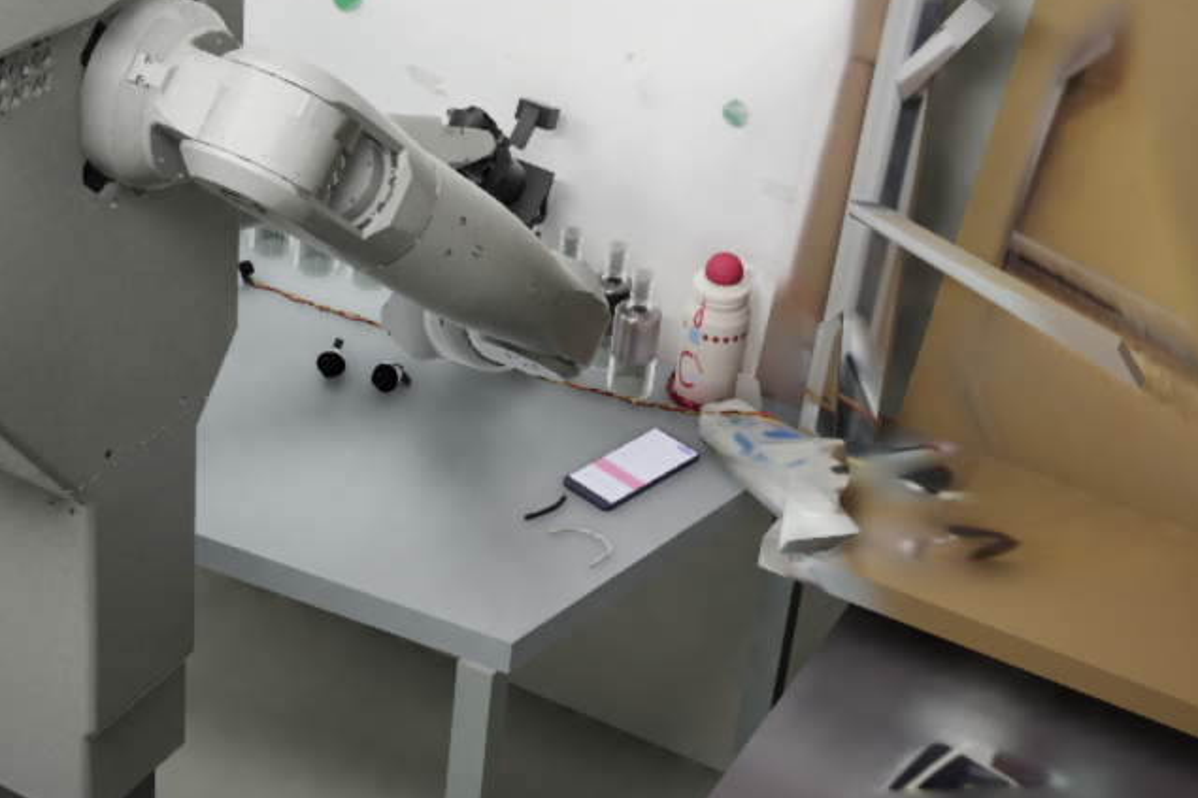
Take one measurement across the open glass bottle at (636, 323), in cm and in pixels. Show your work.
Real size ≈ 15.2 cm
Opposite edges: (628, 395), (644, 268)
Size in pixels = √((644 − 628)² + (395 − 268)²) = 128 px
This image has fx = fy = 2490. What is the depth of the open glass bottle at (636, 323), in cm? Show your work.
Depth = focal length × real size ÷ size in pixels = 2490 × 15.2 ÷ 128 = 295.7 cm
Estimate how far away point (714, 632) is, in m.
3.355
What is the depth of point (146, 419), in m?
2.174
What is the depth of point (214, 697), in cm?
347.9
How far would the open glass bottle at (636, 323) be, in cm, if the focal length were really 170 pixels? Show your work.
Depth = focal length × real size ÷ size in pixels = 170 × 15.2 ÷ 128 = 20.2 cm
